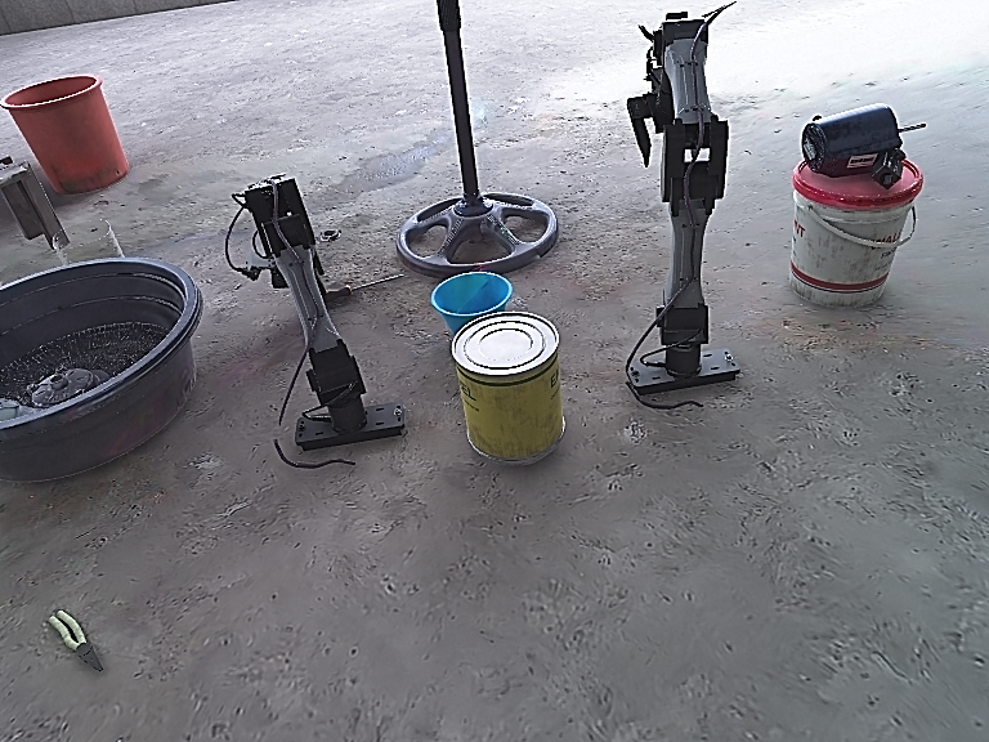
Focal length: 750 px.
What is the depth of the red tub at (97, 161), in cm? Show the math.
Physical size ≈ 40.3 cm
Opposite edges: (47, 81), (82, 192)
Size in pixels = √((82 - 47)² + (192 - 81)²) = 116 px
Depth = focal length × physical size / size in pixels = 750 × 40.3 / 116 = 260.6 cm
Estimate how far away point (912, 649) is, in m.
0.940
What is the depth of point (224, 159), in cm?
260.2
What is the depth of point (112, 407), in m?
1.324
